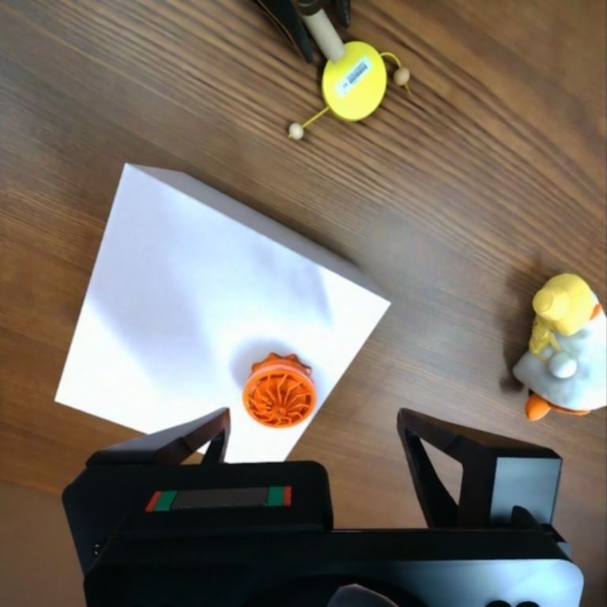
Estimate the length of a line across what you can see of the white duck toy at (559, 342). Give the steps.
Physical span ≈ 14.1 cm
Endpoints: (559, 275), (559, 411)
Span in pixels = 411 - 275 = 136 px
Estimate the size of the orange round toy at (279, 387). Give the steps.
Physical span ≈ 5.2 cm
Endpoints: (279, 355), (279, 428)
Span in pixels = 428 - 355 = 73 px
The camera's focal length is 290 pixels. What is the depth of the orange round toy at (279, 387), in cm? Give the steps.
Depth = focal length · physical span / span in pixels = 290 · 5.2 / 73 = 20.7 cm
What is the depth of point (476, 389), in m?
0.350
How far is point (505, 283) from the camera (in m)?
0.303
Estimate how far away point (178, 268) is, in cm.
19.2
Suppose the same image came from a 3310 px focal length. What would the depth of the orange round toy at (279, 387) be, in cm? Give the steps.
Depth = focal length · physical span / span in pixels = 3310 · 5.2 / 73 = 235.8 cm
